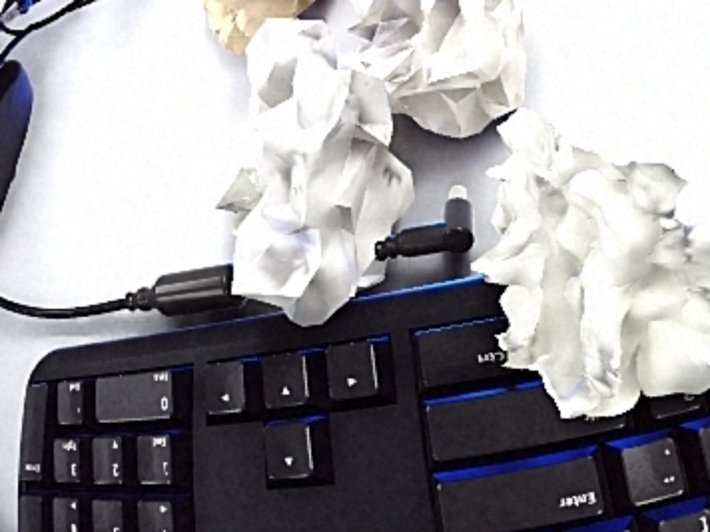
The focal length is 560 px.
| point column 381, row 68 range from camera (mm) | 153 |
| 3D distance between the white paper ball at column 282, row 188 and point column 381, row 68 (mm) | 46 |
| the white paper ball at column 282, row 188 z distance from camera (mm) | 140 |
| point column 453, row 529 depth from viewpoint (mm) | 118 |
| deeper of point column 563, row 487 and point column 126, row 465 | point column 126, row 465 |
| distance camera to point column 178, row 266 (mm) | 202 |
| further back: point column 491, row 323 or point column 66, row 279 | point column 66, row 279 |
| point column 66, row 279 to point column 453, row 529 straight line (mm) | 184 |
